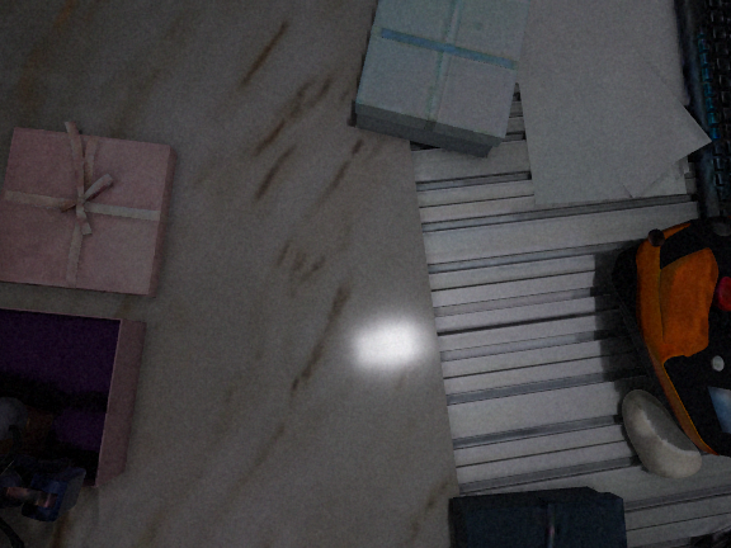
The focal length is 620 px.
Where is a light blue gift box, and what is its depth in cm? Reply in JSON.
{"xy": [414, 132], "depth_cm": 64.0}
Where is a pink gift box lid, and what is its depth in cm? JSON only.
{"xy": [65, 240], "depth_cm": 59.1}
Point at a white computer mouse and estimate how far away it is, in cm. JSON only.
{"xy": [655, 424], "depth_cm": 61.5}
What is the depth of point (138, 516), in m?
0.59
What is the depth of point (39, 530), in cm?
58.1
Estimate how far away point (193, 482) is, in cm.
59.9
